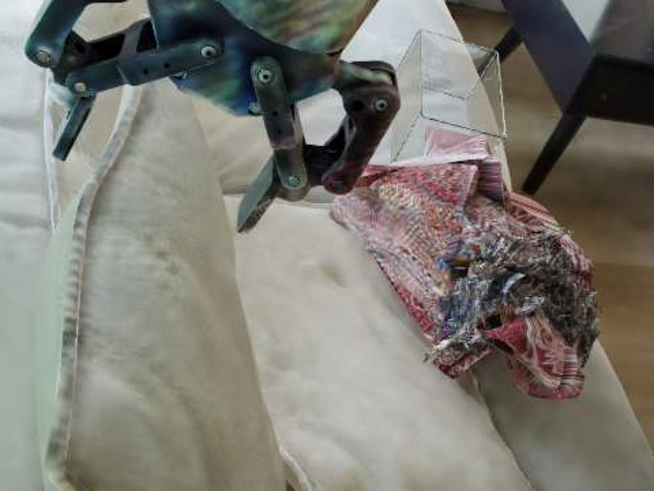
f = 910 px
So is point (380,177) further from the camera than 2000 millimeters, would you say?
nope
Work out how far point (387,345) is from the camera's viewpoint.
964 millimeters
Point (256,269) vs point (78,169): how much deeper into the scene is the first?
263 millimeters
Can you tell how far the red patterned blanket at (463,221) is from the camera?
973 millimeters
what depth is point (589,274) at
1115 millimeters
Report the depth value at point (462,303).
930 millimeters
Range to point (369,8)?
349 millimeters
I need the actual distance from the red patterned blanket at (463,221) to point (380,177), not the on-screen one.
141 millimeters
